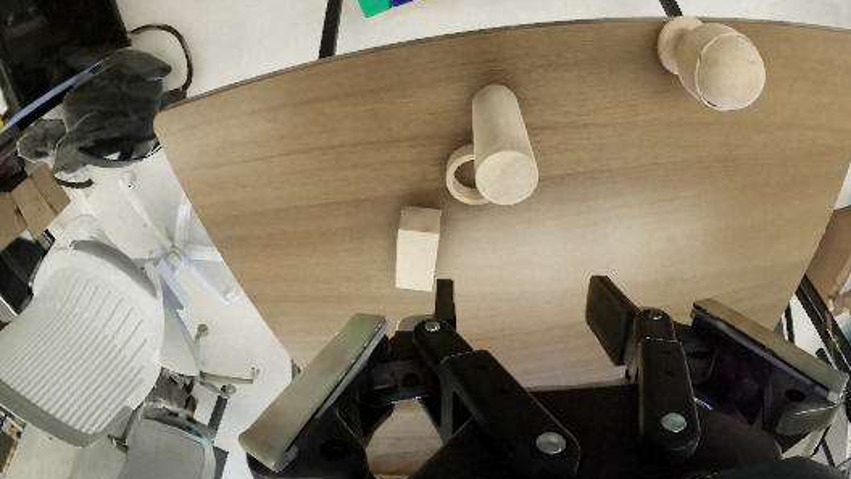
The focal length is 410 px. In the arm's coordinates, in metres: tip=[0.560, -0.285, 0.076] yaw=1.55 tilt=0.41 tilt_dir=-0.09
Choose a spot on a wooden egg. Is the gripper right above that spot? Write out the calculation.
Wooden egg: at (735, 58)
Where the gripper would land: (498, 142)
Offset right in the picture ~ 0.109 m
Offset up in the picture ~ 0.093 m
Picture right, in the arm's axes = (cos(yaw), sin(yaw)) = (cos(1.55), sin(1.55)) = (0.021, 1.000)
Picture up, in the arm's axes = (-sin(yaw), cos(yaw)) = (-1.000, 0.021)
Move = offset right * picture right + offset up * picture up = 0.109 * (0.021, 1.000) + 0.093 * (-1.000, 0.021) = (-0.091, 0.111) m
Goal = tip + move = (0.560, -0.285) + (-0.091, 0.111) = (0.469, -0.174) m
Distance to move = sqrt((-0.091)**2 + 0.111**2) = 0.144 m
Lined up (within 0.02 m)? 0.144 >= 0.02, so no
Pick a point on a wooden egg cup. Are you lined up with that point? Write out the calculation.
Wooden egg cup: at (684, 49)
Where the gripper would land: (498, 142)
Offset right in the picture ~ 0.096 m
Offset up in the picture ~ 0.087 m
Picture right, in the arm's axes = (cos(yaw), sin(yaw)) = (cos(1.55), sin(1.55)) = (0.021, 1.000)
Picture up, in the arm's axes = (-sin(yaw), cos(yaw)) = (-1.000, 0.021)
Move = offset right * picture right + offset up * picture up = 0.096 * (0.021, 1.000) + 0.087 * (-1.000, 0.021) = (-0.085, 0.098) m
Goal = tip + move = (0.560, -0.285) + (-0.085, 0.098) = (0.475, -0.187) m
Distance to move = sqrt((-0.085)**2 + 0.098**2) = 0.130 m
Lined up (within 0.02 m)? 0.130 >= 0.02, so no
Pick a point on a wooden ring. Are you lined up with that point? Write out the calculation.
Wooden ring: at (460, 155)
Where the gripper would land: (498, 142)
Offset right in the picture ~ -0.026 m
Offset up in the picture ~ -0.004 m
Picture right, in the arm's axes = (cos(yaw), sin(yaw)) = (cos(1.55), sin(1.55)) = (0.021, 1.000)
Picture up, in the arm's axes = (-sin(yaw), cos(yaw)) = (-1.000, 0.021)
Move = offset right * picture right + offset up * picture up = -0.026 * (0.021, 1.000) + (-0.004) * (-1.000, 0.021) = (0.003, -0.026) m
Goal = tip + move = (0.560, -0.285) + (0.003, -0.026) = (0.563, -0.311) m
Distance to move = sqrt(0.003**2 + (-0.026)**2) = 0.026 m
Lined up (within 0.02 m)? 0.026 >= 0.02, so no
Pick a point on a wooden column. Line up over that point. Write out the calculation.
Wooden column: at (493, 128)
Where the gripper would land: (498, 142)
Offset right in the picture ~ -0.010 m
Offset up in the picture ~ 0.041 m
Picture right, in the arm's axes = (cos(yaw), sin(yaw)) = (cos(1.55), sin(1.55)) = (0.021, 1.000)
Picture up, in the arm's axes = (-sin(yaw), cos(yaw)) = (-1.000, 0.021)
Move = offset right * picture right + offset up * picture up = -0.010 * (0.021, 1.000) + 0.041 * (-1.000, 0.021) = (-0.041, -0.009) m
Goal = tip + move = (0.560, -0.285) + (-0.041, -0.009) = (0.519, -0.294) m
Distance to move = sqrt((-0.041)**2 + (-0.009)**2) = 0.042 m
Lined up before moving (within 0.02 m)? 0.042 >= 0.02, so no
